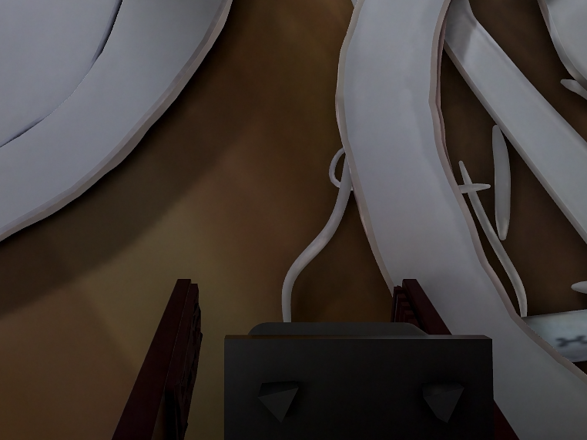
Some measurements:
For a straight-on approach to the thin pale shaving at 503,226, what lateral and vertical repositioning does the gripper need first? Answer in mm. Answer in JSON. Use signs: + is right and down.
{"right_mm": 79, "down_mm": -7}
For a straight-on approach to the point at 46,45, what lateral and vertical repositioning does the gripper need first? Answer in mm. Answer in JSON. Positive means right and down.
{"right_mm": -94, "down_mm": -68}
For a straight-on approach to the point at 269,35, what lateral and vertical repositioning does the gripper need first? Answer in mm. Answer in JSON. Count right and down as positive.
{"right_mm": -7, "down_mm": -71}
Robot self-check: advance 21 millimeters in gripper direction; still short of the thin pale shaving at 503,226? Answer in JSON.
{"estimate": true}
